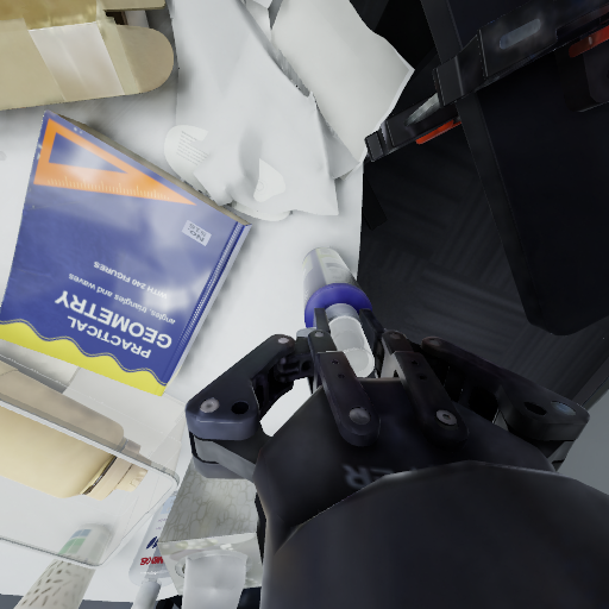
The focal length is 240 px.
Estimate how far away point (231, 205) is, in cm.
27.5
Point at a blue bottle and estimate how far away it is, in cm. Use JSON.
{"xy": [320, 286], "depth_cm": 17.8}
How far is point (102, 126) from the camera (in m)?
0.246
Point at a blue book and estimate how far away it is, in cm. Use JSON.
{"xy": [127, 250], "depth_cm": 24.5}
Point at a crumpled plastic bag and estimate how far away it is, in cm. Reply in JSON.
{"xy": [231, 76], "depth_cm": 22.7}
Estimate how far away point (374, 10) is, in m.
0.770
